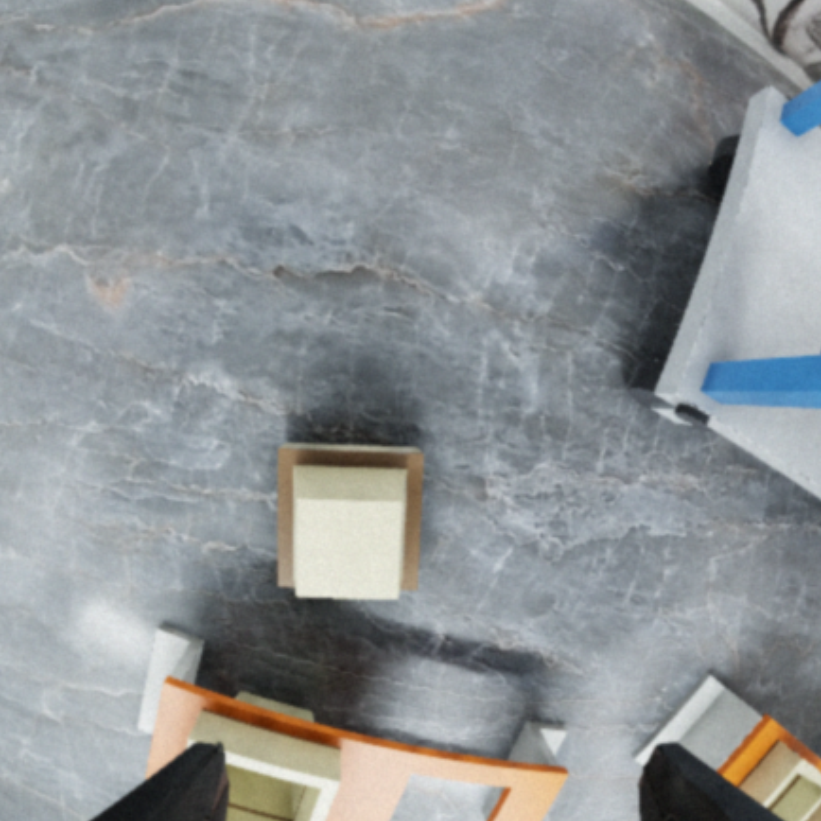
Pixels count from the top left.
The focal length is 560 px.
the trolley at pixel x=789, y=339 lateral side vs the fingertips ... right
fingertip-to-beige square container at pixel x=364, y=530 displacement (cm; count right and up and forward as positive) ... -2, 1, 8
Hand cam up/down from the gripper axis for the trolley at pixel x=789, y=339 ... up
forward distance from fingertips along the gripper's pointing direction to the trolley at pixel x=789, y=339 (cm) ... 10
